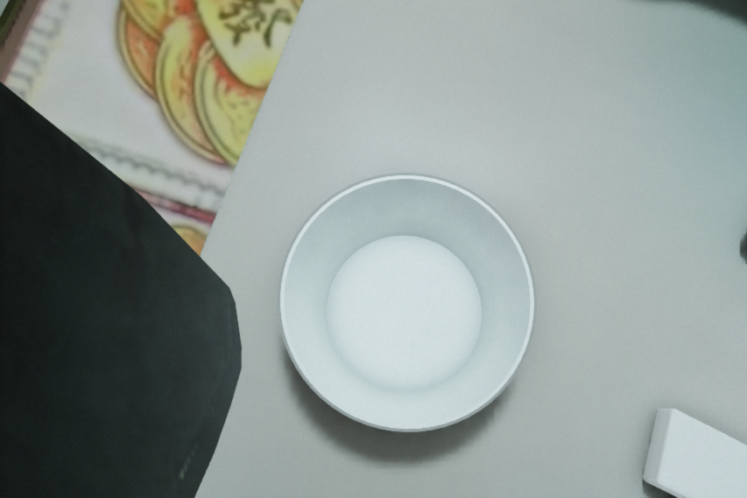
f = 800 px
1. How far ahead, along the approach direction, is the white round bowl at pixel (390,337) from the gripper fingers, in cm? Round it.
28 centimetres.
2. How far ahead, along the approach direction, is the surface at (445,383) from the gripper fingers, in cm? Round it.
26 centimetres.
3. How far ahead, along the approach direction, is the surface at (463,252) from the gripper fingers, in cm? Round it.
30 centimetres.
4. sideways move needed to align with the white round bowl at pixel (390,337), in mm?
37 millimetres to the left.
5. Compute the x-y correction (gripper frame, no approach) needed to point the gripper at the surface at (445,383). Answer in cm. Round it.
1 centimetre to the left, then 21 centimetres down.
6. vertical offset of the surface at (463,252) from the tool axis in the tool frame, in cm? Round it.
Move 15 centimetres down.
